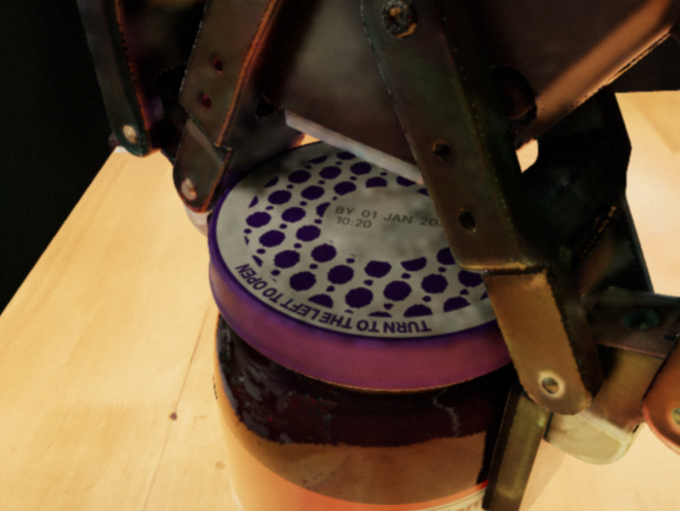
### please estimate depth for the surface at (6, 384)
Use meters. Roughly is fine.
0.42 meters.

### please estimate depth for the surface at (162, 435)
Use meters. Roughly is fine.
0.38 meters.

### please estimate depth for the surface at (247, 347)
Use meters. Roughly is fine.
0.12 meters.

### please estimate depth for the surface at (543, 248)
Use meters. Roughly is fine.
0.09 meters.

